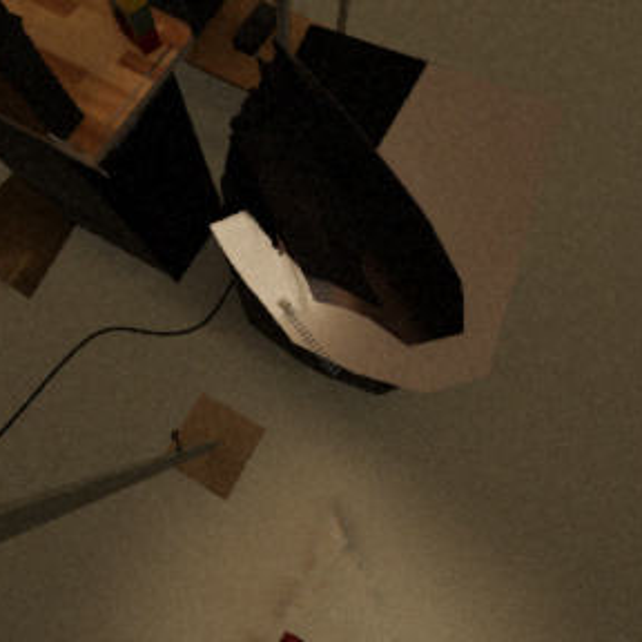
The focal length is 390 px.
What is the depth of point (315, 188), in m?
0.504
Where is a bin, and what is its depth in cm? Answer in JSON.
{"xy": [395, 99], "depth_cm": 59.1}
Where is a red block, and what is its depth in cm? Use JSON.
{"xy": [143, 45], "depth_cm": 52.7}
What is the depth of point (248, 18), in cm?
98.2
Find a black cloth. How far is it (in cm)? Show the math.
Location: (293, 181)
Endpoints: (241, 109), (452, 336)
Size in pixels = √((452 − 241)² + (336 − 109)²) = 310 px
Physical size ≈ 41.2 cm
Depth = focal length × physical size / size in pixels = 390 × 41.2 / 310 = 51.8 cm
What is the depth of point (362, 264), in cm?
49.3
